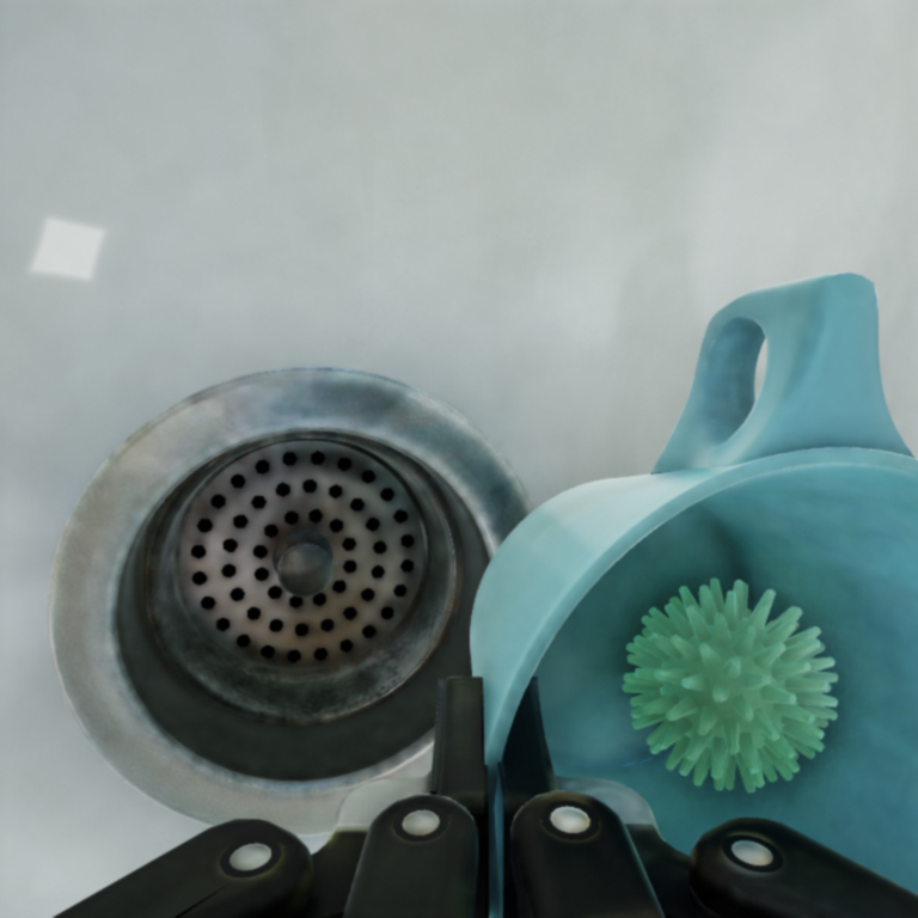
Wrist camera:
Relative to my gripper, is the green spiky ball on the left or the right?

right

